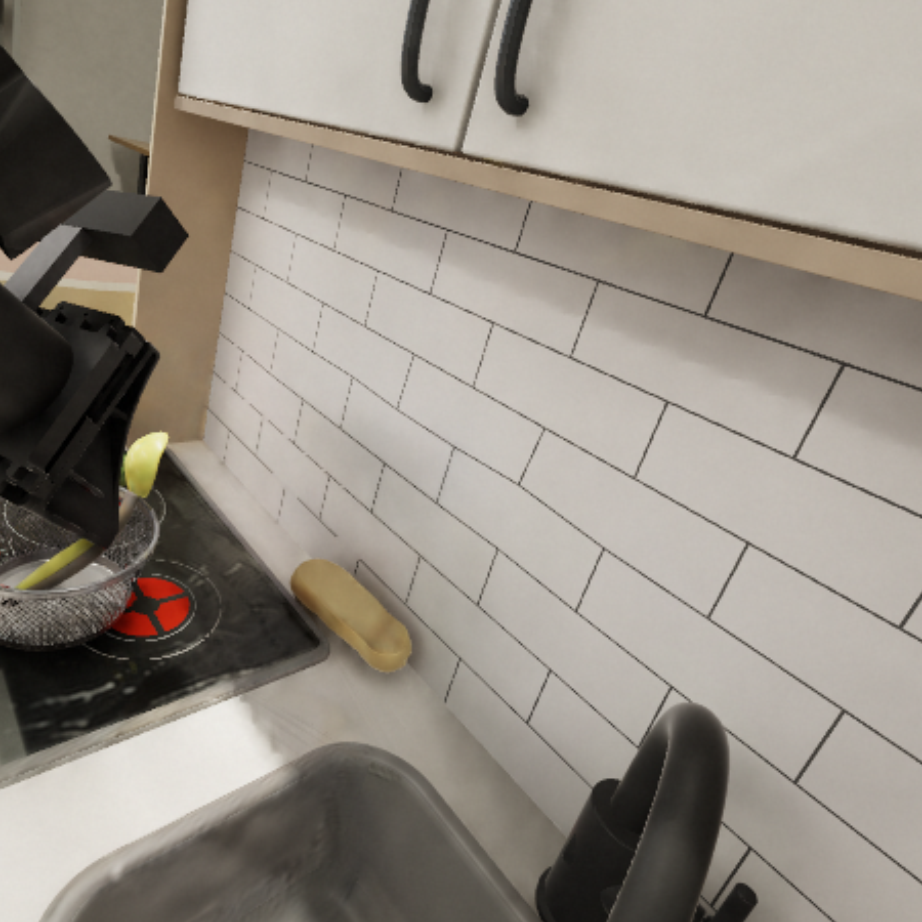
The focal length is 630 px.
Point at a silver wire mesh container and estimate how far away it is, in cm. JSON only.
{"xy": [99, 576], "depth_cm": 39.8}
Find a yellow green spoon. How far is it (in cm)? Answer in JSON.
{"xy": [144, 447], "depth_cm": 38.0}
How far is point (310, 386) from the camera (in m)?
0.464
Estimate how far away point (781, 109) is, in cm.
17.1
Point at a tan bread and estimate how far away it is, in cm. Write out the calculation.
Location: (369, 632)
Endpoints: (299, 563), (405, 662)
Apparent size = √((405 − 299)² + (662 − 563)²) = 145 px
Physical size ≈ 9.6 cm
Depth = focal length × physical size / apparent size = 630 × 9.6 / 145 = 41.7 cm
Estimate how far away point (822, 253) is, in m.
0.166
